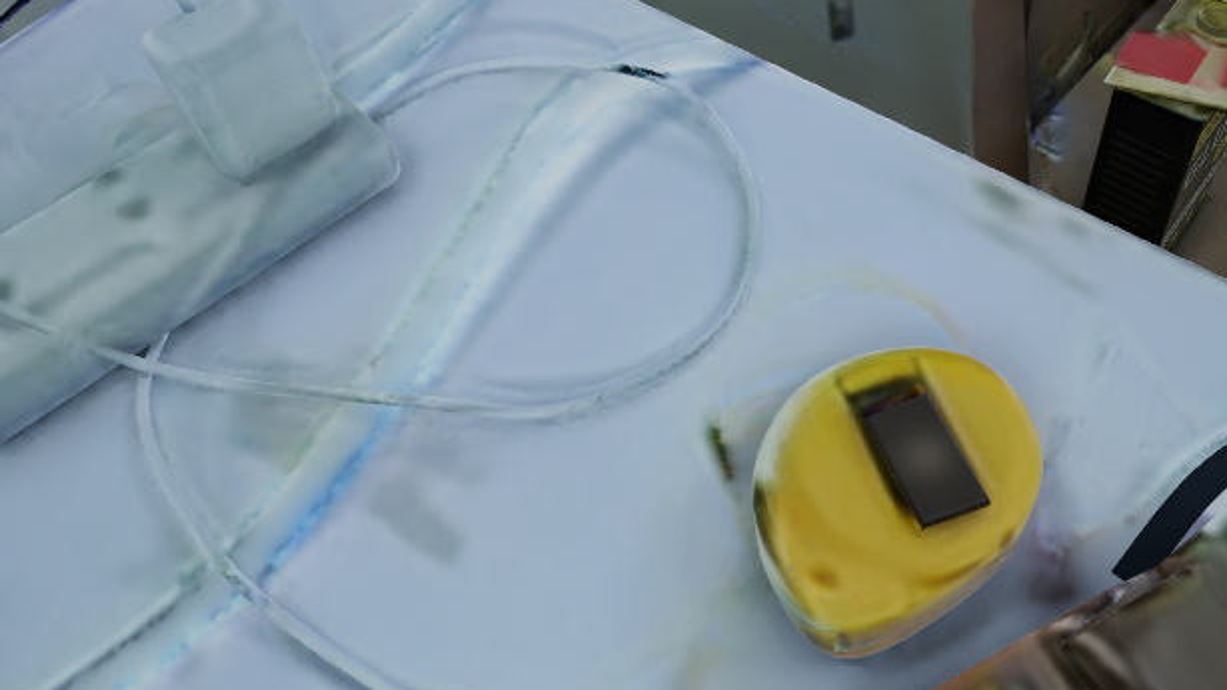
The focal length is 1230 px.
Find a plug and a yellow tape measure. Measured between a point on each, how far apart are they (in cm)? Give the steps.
Plug: at (280, 87), depth ≈ 32.3 cm
Yellow tape measure: at (900, 485), depth ≈ 25.6 cm
Difference in the image plane ≈ 18.0 cm
Depth difference = 32.3 - 25.6 = 6.7 cm
Total distance = sqrt(difference in the image plane^2 + depth difference^2) = sqrt(18.0^2 + 6.7^2) = 19.2 cm
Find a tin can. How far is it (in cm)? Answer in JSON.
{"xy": [1174, 149], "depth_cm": 109.1}
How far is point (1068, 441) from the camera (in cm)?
29.9
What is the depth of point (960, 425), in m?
0.267
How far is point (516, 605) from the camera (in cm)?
27.9
